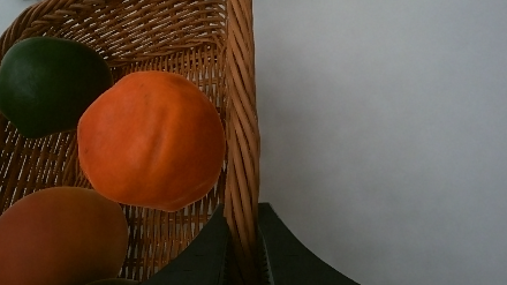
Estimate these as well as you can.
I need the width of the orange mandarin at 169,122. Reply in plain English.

The width across the orange mandarin at 169,122 works out to 7.1 cm.

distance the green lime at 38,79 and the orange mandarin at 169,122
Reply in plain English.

Measured point to point, the green lime at 38,79 and the orange mandarin at 169,122 are 10.8 cm apart.

